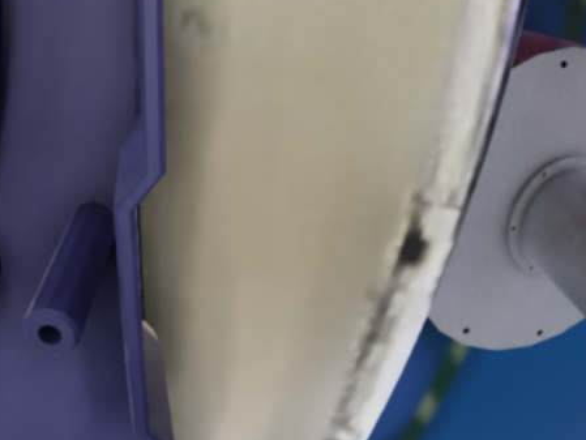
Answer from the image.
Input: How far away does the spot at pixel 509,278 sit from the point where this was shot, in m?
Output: Approximately 0.826 m
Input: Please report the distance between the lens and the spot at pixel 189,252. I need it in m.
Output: Approximately 0.098 m
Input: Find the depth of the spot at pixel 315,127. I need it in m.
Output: Approximately 0.091 m
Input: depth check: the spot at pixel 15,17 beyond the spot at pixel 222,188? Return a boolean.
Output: False
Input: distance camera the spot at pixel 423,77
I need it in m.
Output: Approximately 0.091 m
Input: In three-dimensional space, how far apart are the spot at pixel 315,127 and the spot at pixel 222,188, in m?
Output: Approximately 0.019 m
